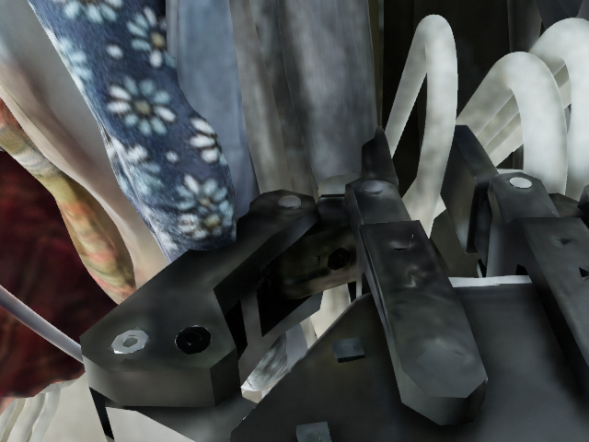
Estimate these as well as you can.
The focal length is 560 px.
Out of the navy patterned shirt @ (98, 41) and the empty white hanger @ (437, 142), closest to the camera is the navy patterned shirt.
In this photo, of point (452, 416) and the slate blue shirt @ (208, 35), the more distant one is the slate blue shirt @ (208, 35).
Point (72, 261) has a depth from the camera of 13.5 inches.
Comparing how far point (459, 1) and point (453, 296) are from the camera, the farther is point (459, 1).
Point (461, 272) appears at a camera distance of 14.6 inches.
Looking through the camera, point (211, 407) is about 3.4 inches away.
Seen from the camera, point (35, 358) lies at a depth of 13.1 inches.
